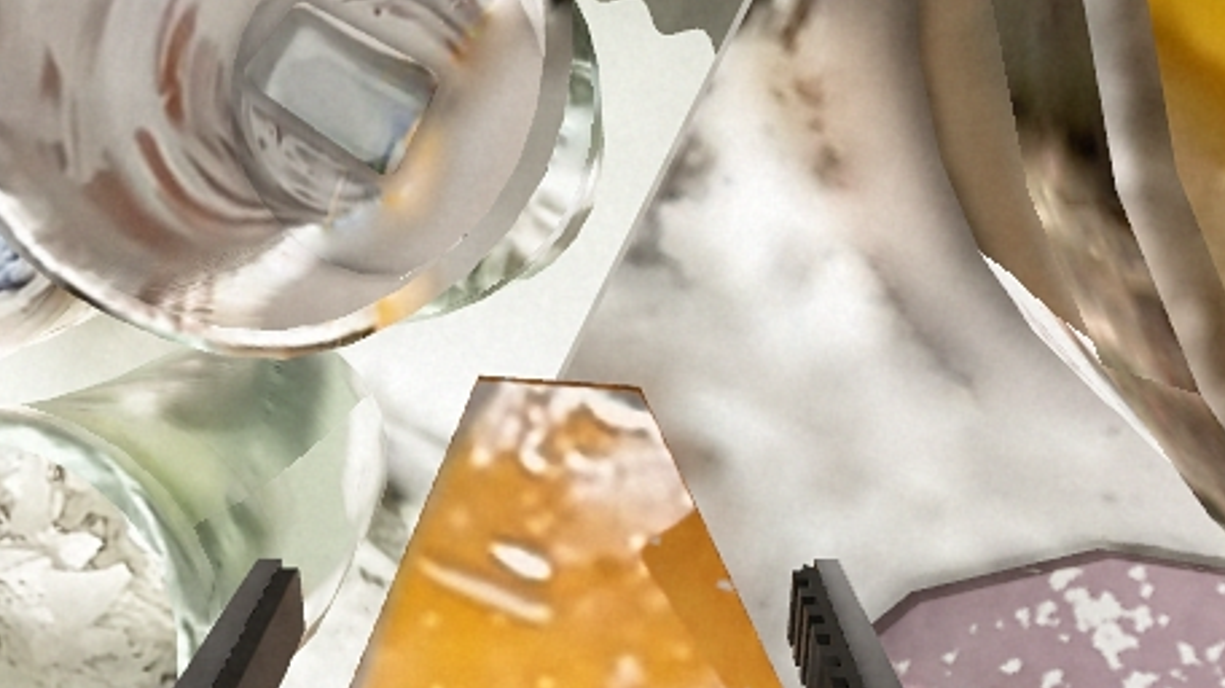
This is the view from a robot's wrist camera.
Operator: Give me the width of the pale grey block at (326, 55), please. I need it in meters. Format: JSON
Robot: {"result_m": 0.070}
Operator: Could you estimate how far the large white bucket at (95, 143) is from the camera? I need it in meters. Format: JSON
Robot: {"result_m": 0.451}
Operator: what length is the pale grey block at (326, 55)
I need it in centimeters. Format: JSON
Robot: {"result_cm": 11.0}
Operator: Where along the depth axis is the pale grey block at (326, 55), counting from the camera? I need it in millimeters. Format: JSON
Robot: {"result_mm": 577}
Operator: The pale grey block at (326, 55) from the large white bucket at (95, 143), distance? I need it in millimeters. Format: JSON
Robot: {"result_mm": 166}
